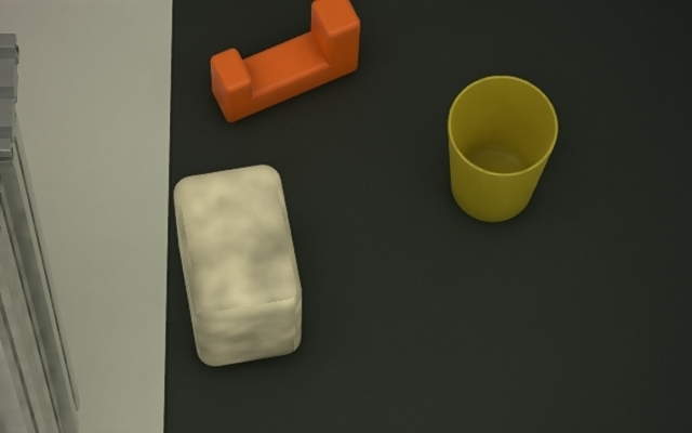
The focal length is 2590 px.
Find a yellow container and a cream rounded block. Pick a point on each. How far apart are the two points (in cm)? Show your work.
Yellow container: pixel (494, 109), depth ≈ 174.1 cm
Cream rounded block: pixel (240, 262), depth ≈ 163.9 cm
Gap in the image plane ≈ 19.5 cm
Depth gap = 174.1 - 163.9 = 10.2 cm
Straight-line distance = √(gap in the image plane² + depth gap²) = √(19.5² + 10.2²) = 22.0 cm
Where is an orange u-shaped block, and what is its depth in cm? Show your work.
Pixel: (252, 92)
Edges: (212, 87), (359, 25)
Span in pixels = √((359 - 212)² + (87 - 25)²) = 160 px
True span ≈ 11.2 cm
Distance = focal length × true span / span in pixels = 2590 × 11.2 / 160 = 181.3 cm
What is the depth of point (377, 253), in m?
1.762
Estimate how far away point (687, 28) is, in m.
1.830
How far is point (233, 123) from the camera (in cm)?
179.6
